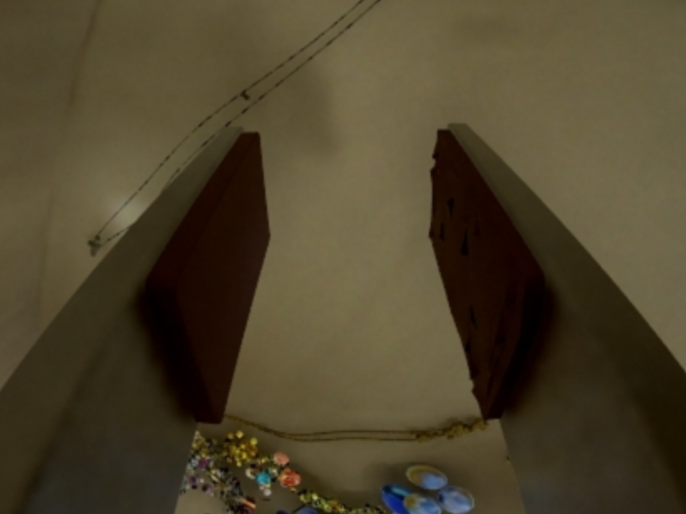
Is the tool tip left of the gold chain necklace at x=459, y=426? Return a boolean.
true
depth of the gold chain necklace at x=459, y=426
(Unit: centimeters) No need to be exact. Leave out the unit.
13
Up or down from the gripper's aim in the wrist cam: how far to the gold chain necklace at x=459, y=426 (centimeters)? No need to be exact. Leave out the unit. Count down as positive.
9
Which horizontal and vertical shift centers the end effector on the surface at x=311, y=44 (centimeters)? No need to be exact. Leave out the unit. Count right and down as positive.
-1, -2
Tell me the distance from the camera to the surface at x=311, y=44. (Unit: centimeters) No need to be exact. Leave out the unit.
10
